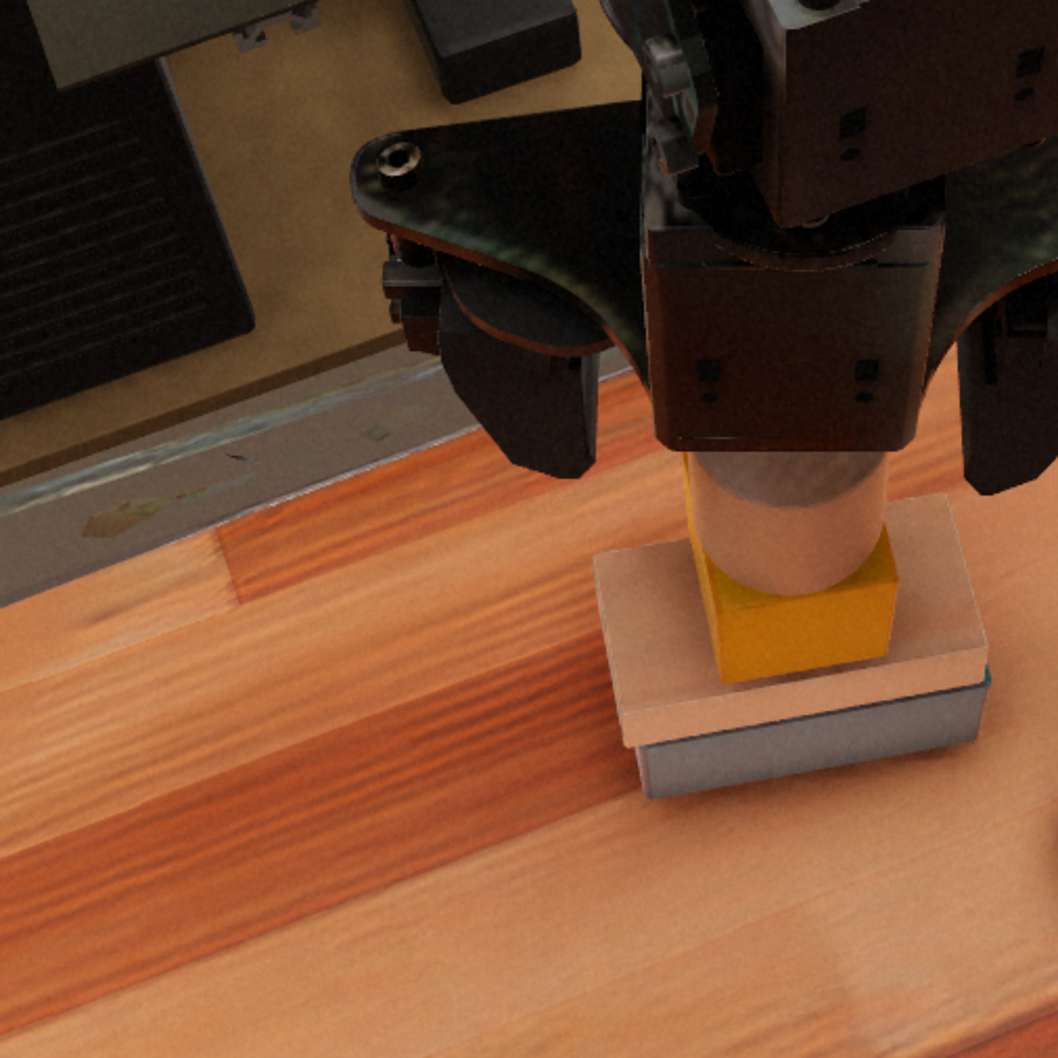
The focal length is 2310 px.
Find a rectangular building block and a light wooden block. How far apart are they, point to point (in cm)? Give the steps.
Rectangular building block: at (718, 755), depth: about 39.1 cm
Light wooden block: at (937, 588), depth: about 37.6 cm
Gap across the image: about 4.6 cm
Depth gap = 39.1 - 37.6 = 1.5 cm
Distance = sqrt(gap across the image^2 + depth gap^2) = sqrt(4.6^2 + 1.5^2) = 4.8 cm
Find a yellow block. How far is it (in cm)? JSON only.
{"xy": [789, 622], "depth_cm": 35.1}
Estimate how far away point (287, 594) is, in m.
0.430
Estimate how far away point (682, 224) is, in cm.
21.9
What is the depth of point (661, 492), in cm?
43.7
